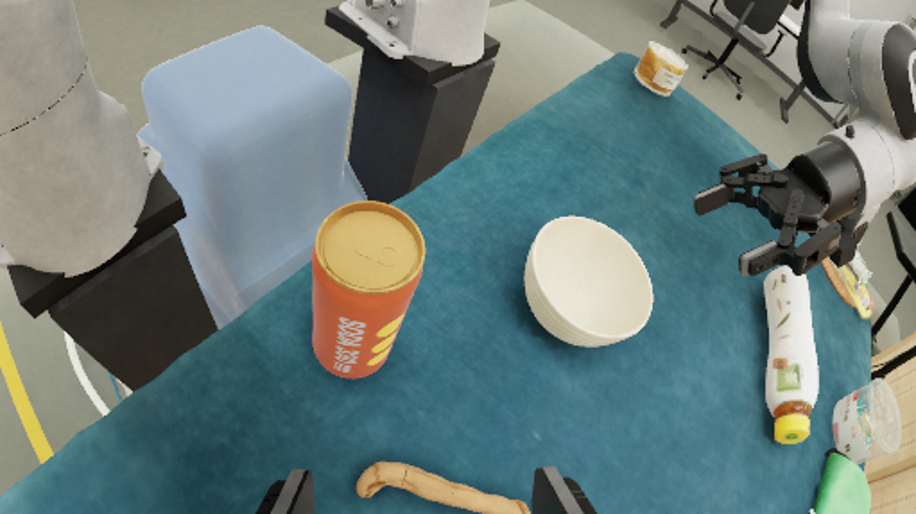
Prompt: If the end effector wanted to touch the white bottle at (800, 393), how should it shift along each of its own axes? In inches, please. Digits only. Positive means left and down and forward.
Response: (-15.5, +2.6, +6.1)

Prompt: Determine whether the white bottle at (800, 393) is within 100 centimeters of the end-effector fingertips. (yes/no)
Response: yes

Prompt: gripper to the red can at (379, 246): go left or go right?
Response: left

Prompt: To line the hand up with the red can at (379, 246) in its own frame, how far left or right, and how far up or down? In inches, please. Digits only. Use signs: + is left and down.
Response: (+0.8, -3.6)

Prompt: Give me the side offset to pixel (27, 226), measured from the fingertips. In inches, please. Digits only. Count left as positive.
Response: +11.4

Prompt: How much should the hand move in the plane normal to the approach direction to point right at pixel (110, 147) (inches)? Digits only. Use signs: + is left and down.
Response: (+9.1, -6.4)

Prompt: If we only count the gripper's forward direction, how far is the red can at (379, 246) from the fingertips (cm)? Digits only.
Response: 7.0

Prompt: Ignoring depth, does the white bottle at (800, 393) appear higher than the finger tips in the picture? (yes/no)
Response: yes

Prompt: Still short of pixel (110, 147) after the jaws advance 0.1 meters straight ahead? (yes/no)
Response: yes

